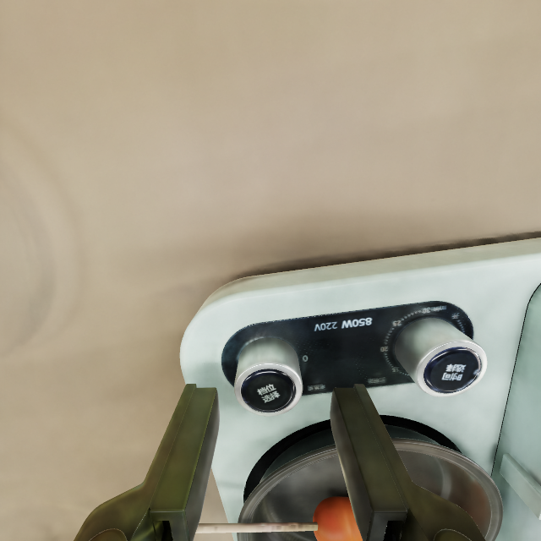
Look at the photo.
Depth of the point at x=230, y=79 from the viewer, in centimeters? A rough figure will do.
About 14 cm.
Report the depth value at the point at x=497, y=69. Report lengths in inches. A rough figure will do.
5 in from the camera.
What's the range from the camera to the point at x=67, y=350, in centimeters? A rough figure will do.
Its depth is about 19 cm.
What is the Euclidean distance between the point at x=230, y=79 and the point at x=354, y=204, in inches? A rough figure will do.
Estimated: 4 in.
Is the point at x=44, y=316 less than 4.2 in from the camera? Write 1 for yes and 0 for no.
0
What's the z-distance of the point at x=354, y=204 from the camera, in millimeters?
It's 157 mm away.
